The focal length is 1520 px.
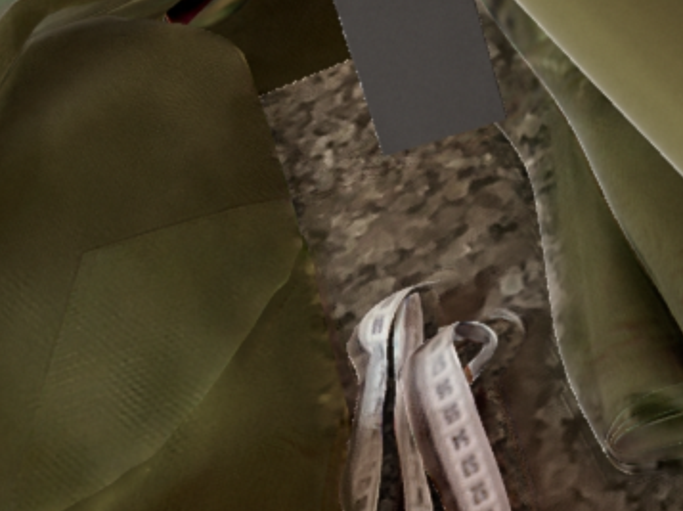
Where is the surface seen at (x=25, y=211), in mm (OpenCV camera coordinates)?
(-125, -17, 603)

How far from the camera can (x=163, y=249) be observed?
0.575m

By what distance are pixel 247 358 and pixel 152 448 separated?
0.158 ft

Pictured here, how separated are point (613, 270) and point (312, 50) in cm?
51.4

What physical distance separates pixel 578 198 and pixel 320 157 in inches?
5.43

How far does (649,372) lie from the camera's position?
18.09 inches

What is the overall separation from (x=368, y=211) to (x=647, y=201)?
143 mm

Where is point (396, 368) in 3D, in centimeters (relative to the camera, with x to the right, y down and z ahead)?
(2.0, 4.0, 53.4)

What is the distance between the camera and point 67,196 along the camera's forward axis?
601 mm

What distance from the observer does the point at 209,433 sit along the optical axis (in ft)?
1.734

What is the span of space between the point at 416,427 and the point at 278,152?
0.626 feet

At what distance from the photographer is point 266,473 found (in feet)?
1.670

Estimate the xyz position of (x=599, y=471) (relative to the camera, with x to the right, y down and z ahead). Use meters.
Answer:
(0.083, 0.069, 0.484)

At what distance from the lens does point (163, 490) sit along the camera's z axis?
20.33 inches

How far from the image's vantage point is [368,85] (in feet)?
0.994

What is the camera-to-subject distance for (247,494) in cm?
50.5

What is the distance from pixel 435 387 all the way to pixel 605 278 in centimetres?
6.5

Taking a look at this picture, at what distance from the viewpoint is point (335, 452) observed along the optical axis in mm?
510
